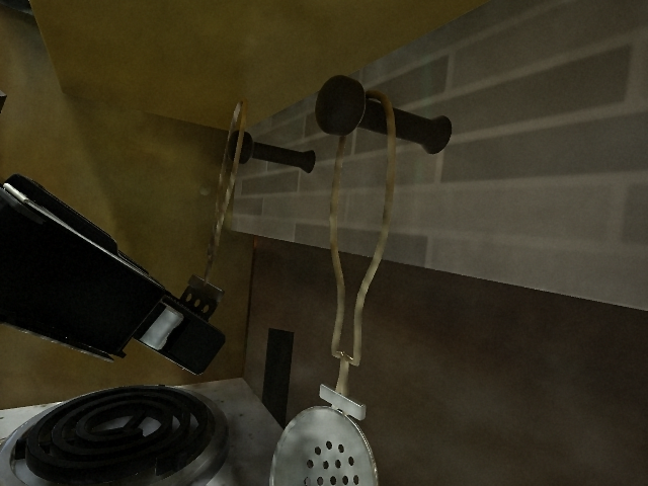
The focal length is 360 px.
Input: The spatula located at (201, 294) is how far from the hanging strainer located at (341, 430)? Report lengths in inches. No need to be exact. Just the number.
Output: 4
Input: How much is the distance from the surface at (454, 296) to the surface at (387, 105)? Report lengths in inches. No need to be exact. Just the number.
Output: 3
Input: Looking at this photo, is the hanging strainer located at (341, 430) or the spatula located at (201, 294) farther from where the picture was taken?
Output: spatula
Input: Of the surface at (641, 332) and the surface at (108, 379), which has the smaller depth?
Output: surface at (641, 332)
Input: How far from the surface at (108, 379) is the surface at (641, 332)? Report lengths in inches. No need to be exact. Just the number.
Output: 13
